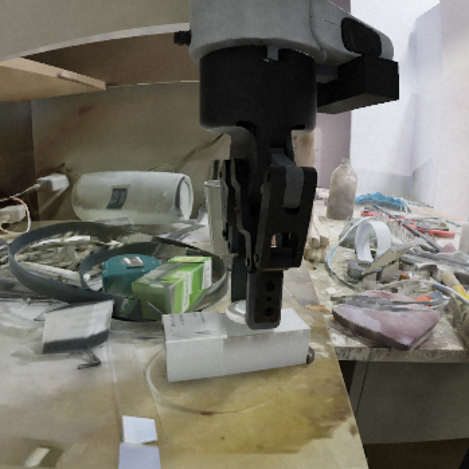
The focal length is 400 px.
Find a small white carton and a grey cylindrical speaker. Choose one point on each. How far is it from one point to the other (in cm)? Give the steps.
Small white carton: at (230, 342), depth ≈ 26.1 cm
Grey cylindrical speaker: at (171, 202), depth ≈ 61.3 cm
Difference across the image ≈ 18.8 cm
Depth difference = 61.3 − 26.1 = 35.2 cm
Straight-line distance = √(difference across the image² + depth difference²) = √(18.8² + 35.2²) = 39.9 cm
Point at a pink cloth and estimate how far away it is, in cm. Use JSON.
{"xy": [403, 324], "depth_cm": 45.3}
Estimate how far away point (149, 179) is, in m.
0.622
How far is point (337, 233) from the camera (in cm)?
97.9
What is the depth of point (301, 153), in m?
0.515
